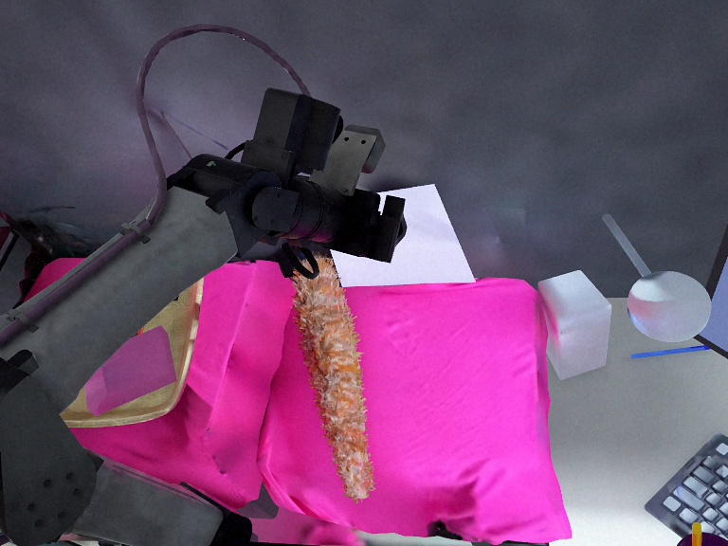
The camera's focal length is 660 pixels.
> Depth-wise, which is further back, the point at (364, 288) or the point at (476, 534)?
the point at (364, 288)
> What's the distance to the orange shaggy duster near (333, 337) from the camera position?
98.2 cm
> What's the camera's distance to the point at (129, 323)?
45.6 cm
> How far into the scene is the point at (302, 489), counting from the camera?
92.9 cm
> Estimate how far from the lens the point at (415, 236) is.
100.4 cm
